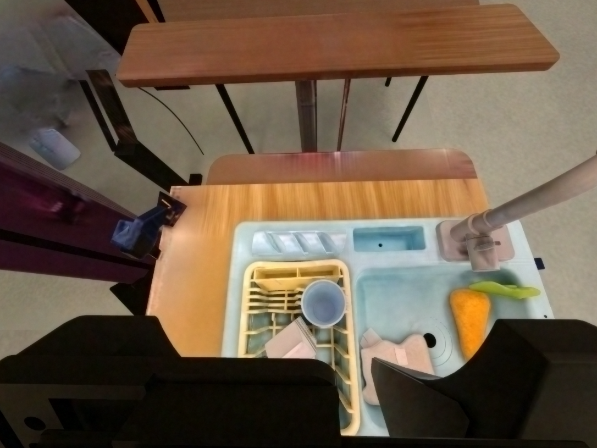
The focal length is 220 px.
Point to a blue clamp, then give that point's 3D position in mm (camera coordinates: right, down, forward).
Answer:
[141,235], at (-231, 20, 338)

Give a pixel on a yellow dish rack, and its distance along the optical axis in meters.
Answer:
(285, 276), 0.315 meters

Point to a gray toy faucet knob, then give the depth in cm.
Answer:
(477, 248), 21.9 cm

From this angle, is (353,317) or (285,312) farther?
(285,312)

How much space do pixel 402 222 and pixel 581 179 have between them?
163 mm

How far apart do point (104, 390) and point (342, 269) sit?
0.254 m

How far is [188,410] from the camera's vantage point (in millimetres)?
31

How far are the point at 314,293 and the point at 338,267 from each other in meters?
0.044

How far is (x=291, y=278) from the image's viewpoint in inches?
10.73

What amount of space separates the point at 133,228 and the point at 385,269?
36.6 cm

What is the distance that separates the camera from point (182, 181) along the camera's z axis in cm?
108.4

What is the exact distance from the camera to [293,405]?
0.101 feet

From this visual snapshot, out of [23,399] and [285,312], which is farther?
[285,312]

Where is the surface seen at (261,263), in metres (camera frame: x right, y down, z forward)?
(-0.046, 0.053, 0.282)

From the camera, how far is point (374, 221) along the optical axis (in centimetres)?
29.3

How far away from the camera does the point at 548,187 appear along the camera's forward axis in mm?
151

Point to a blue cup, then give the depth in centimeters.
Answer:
(330, 300), 29.0 centimeters

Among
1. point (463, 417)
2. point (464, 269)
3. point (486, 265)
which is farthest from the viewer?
point (464, 269)

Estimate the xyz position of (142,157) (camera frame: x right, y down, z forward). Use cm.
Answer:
(-56.9, -23.8, 84.9)

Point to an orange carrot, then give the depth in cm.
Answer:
(469, 328), 26.3 cm

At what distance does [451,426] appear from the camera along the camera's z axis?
2.27 inches

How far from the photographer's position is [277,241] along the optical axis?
11.18 inches

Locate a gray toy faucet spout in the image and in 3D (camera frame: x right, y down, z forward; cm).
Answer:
(593, 169), at (19.7, -3.5, 13.3)
